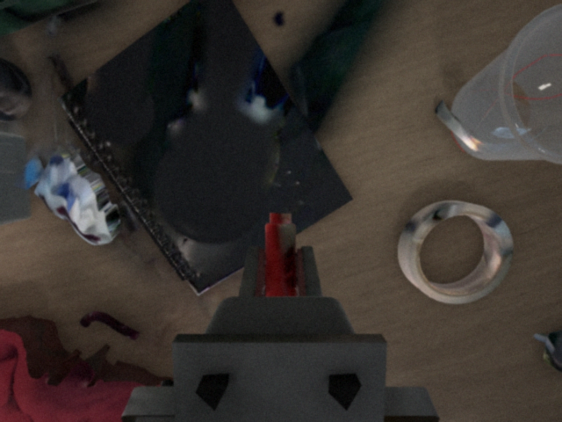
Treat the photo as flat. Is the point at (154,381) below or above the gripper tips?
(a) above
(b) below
b
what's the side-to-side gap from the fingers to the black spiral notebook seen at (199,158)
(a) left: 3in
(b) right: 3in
a
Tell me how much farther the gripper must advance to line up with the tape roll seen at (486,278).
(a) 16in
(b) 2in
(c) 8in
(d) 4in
d
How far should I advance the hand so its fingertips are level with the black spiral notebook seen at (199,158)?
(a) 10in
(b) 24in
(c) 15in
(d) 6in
d
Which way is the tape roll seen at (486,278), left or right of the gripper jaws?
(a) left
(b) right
b
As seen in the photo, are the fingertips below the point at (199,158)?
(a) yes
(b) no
a
